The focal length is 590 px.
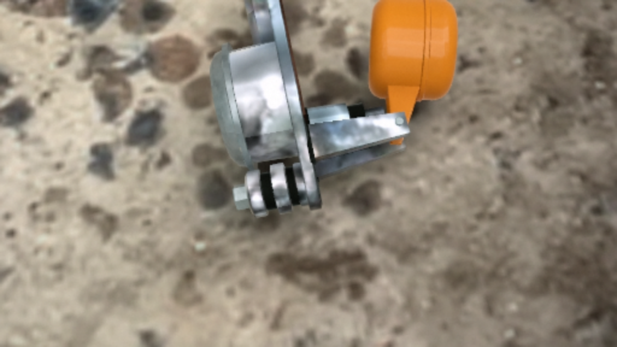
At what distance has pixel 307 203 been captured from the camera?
14.2 centimetres

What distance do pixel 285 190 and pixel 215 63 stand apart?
35mm

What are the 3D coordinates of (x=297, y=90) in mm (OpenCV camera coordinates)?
(-3, -19, 133)

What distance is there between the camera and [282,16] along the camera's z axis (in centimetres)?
13.9

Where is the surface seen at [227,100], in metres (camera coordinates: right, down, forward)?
(-0.019, -0.017, 0.136)

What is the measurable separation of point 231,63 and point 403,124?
4.3 cm

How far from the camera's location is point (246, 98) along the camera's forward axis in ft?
0.447

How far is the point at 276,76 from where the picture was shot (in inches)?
5.37

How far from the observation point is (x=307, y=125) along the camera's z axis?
0.138 metres

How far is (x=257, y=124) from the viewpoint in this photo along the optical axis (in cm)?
13.8

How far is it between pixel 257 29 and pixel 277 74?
0.62 inches

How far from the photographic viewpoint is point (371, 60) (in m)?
0.144

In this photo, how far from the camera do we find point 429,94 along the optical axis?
148mm

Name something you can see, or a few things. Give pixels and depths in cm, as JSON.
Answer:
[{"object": "metal mechanical component", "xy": [425, 72], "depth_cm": 14.2}]

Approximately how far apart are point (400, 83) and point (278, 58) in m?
0.031
